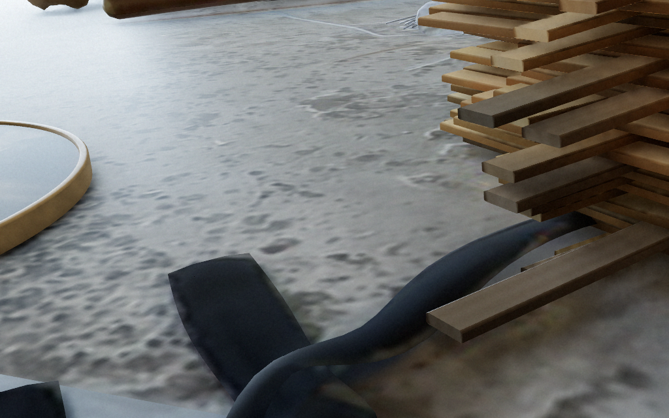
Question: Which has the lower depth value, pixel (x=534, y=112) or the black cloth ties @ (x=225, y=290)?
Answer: pixel (x=534, y=112)

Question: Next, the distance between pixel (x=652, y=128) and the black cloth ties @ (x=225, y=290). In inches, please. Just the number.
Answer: 5.5

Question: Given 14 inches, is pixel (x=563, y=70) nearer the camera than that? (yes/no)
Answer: yes

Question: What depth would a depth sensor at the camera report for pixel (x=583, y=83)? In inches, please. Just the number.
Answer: 8.5

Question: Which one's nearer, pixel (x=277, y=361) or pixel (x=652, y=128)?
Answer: pixel (x=277, y=361)

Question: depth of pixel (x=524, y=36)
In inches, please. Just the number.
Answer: 9.0

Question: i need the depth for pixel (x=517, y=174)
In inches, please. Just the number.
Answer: 8.5

